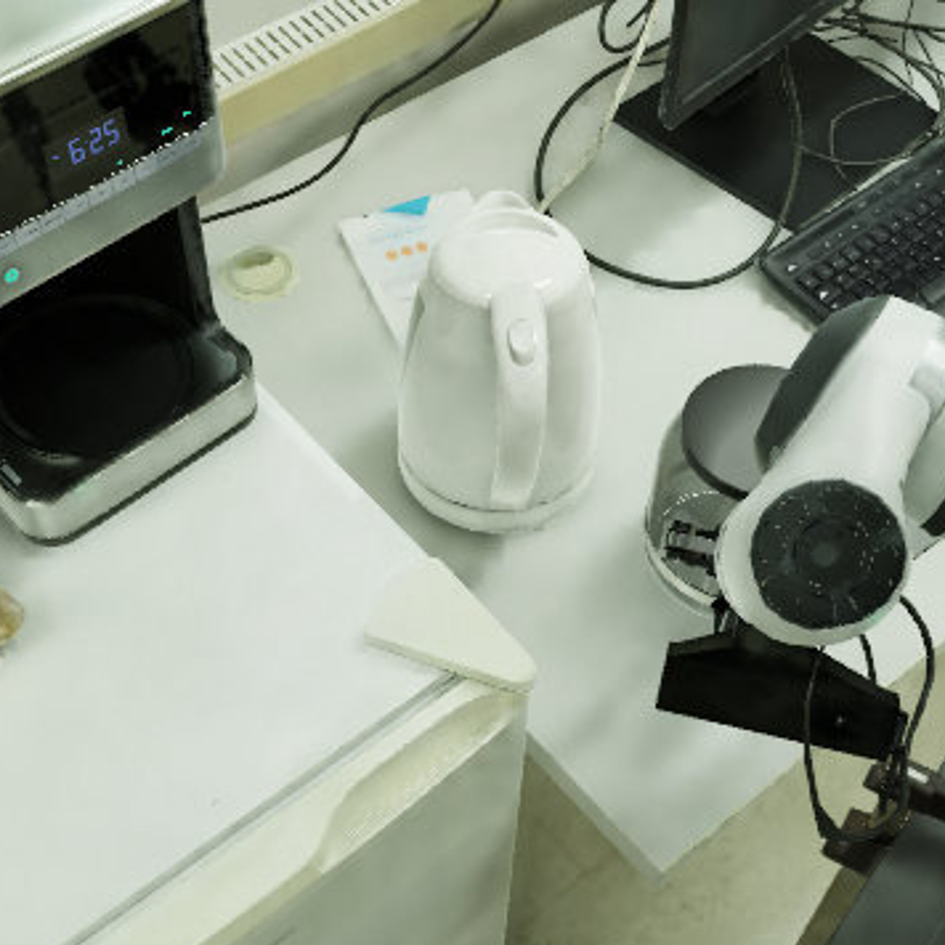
the white kettle at (518, 362) length estimate: 239 millimetres
the white kettle at (518, 362) width: 147 millimetres
the white kettle at (518, 362) depth from viewpoint: 974 millimetres
